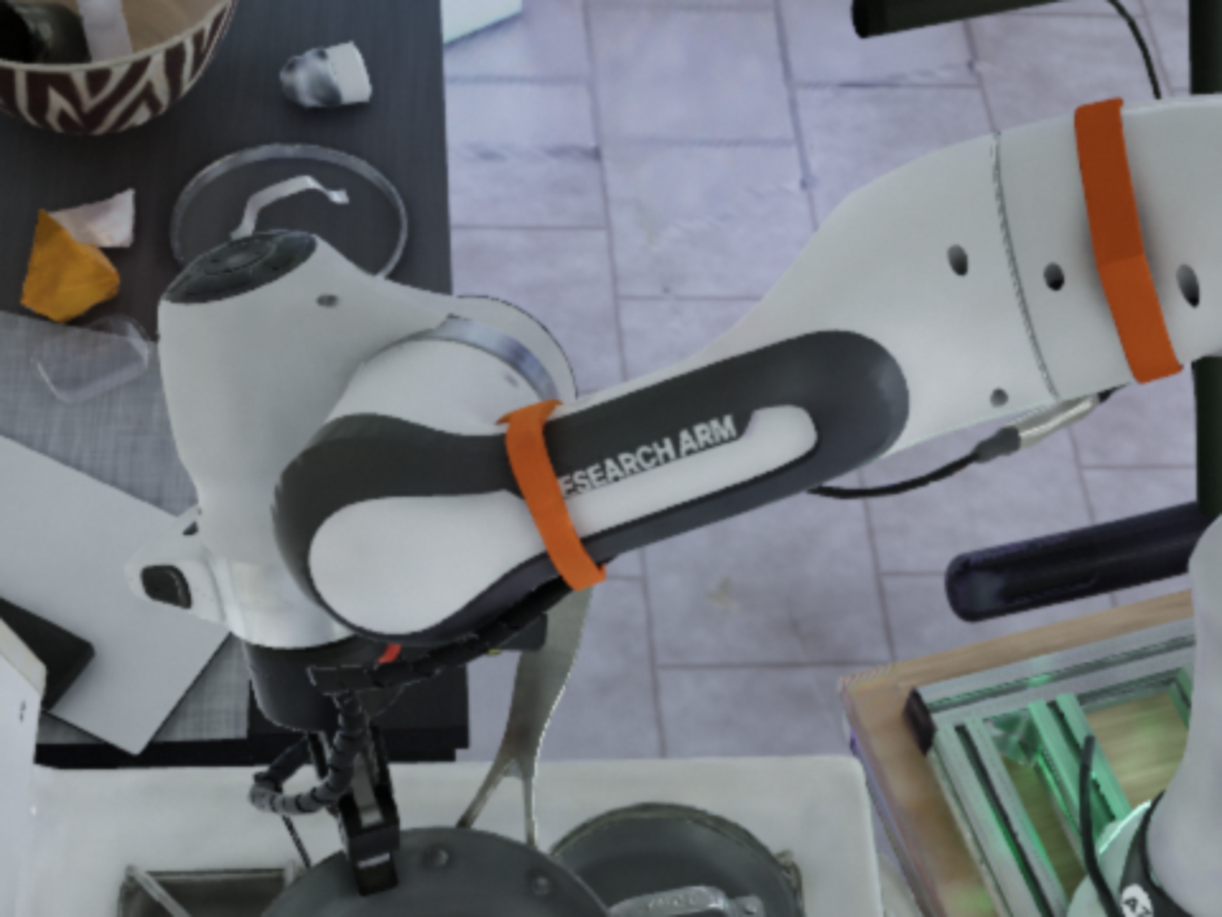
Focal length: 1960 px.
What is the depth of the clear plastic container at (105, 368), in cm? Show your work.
Real span ≈ 9.7 cm
Edge pixels: (42, 381), (147, 335)
Apparent span = √((147 − 42)² + (381 − 335)²) = 115 px
Depth = focal length × real span / apparent span = 1960 × 9.7 / 115 = 165.3 cm
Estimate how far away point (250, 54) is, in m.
1.92
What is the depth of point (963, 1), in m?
1.28
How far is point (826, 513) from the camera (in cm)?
259.9
